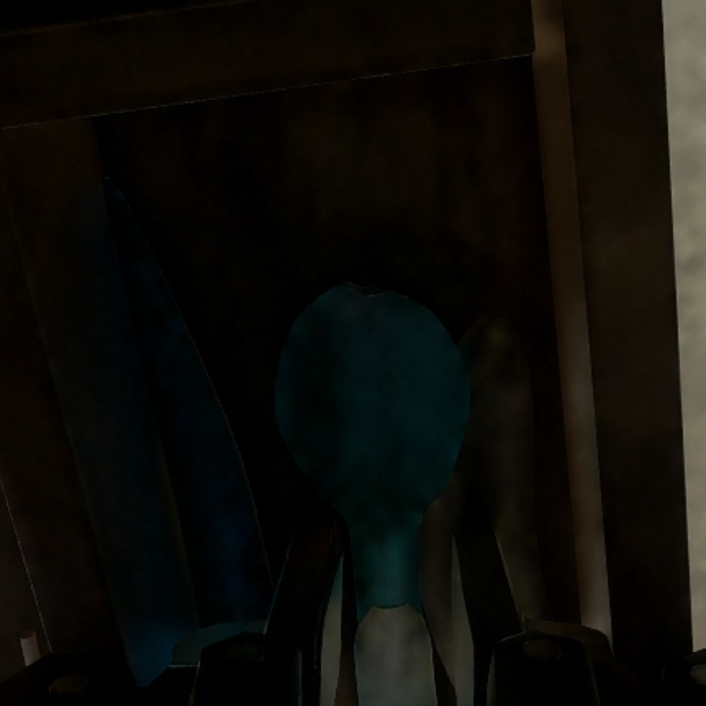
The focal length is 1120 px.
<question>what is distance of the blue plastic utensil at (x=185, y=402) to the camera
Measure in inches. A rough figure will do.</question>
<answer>From the lens, the blue plastic utensil at (x=185, y=402) is about 6 inches away.</answer>
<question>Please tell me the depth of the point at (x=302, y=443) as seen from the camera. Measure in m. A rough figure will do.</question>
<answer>Relative to the camera, the point at (x=302, y=443) sits at a depth of 0.17 meters.</answer>
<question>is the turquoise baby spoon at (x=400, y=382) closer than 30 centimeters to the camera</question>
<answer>yes</answer>
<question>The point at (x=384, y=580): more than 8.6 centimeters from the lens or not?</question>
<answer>yes</answer>
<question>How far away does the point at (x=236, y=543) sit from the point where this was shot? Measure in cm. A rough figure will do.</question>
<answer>The point at (x=236, y=543) lies at roughly 17 centimeters from the camera.</answer>
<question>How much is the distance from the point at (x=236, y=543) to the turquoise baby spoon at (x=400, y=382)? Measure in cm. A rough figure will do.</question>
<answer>The Euclidean distance from the point at (x=236, y=543) to the turquoise baby spoon at (x=400, y=382) measures 3 centimeters.</answer>
